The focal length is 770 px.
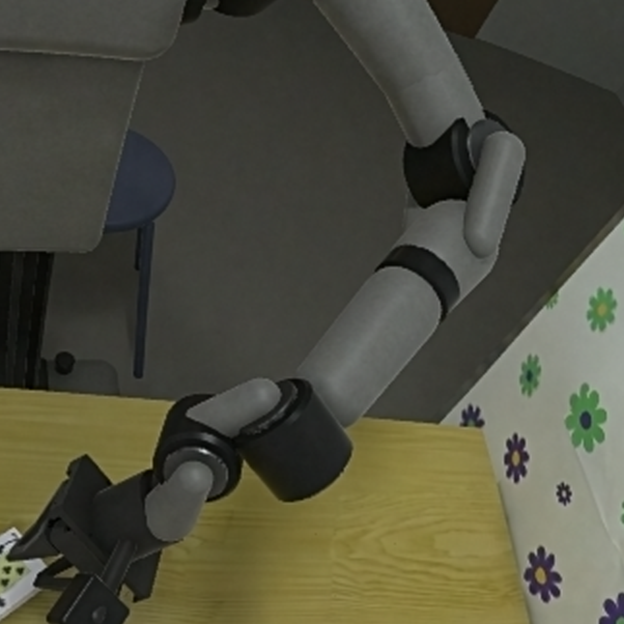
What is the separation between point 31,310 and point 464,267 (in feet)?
2.40

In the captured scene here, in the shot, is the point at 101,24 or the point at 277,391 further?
the point at 101,24

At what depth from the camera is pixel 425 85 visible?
1.916 feet

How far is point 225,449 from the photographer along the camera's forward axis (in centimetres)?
46.8

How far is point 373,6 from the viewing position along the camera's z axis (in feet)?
1.84

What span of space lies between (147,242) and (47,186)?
734 mm

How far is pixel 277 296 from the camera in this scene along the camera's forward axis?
2.08 m

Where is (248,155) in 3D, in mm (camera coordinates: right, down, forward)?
(-202, -504, 2427)

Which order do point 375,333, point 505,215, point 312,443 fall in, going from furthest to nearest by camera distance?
point 505,215 → point 375,333 → point 312,443

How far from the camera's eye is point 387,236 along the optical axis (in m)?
2.42

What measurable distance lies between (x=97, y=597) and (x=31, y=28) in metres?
0.45

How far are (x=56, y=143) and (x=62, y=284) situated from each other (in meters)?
1.19

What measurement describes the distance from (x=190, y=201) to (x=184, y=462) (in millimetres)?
1796

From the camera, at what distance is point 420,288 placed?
21.21 inches

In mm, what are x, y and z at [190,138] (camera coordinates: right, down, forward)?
(-382, -557, 2383)

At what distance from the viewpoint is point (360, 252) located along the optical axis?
7.615ft

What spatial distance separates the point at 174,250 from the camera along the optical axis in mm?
2051

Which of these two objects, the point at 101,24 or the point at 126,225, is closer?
the point at 101,24

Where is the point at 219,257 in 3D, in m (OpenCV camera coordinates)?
(-0.252, -0.150, 2.092)

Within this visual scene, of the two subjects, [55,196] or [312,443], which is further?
[55,196]

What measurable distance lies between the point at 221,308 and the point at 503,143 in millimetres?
1457

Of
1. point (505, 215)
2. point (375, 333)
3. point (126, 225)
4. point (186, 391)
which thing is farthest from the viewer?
point (186, 391)

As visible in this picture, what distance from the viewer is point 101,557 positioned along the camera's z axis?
503mm
